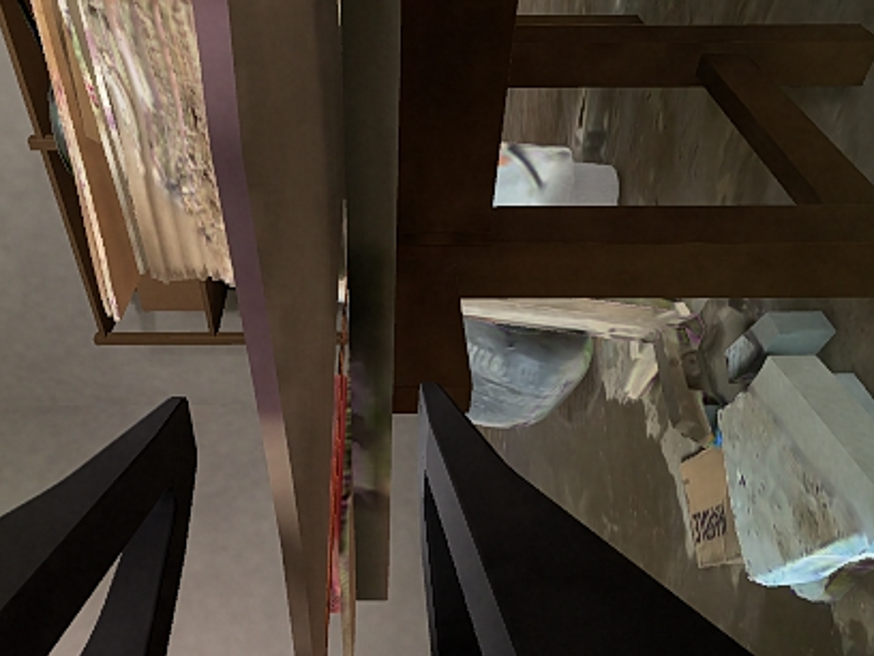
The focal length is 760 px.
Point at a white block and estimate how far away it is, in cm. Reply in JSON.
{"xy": [797, 517], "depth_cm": 64.5}
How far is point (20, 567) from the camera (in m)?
0.073
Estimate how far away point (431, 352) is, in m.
0.369
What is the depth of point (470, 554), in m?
0.075
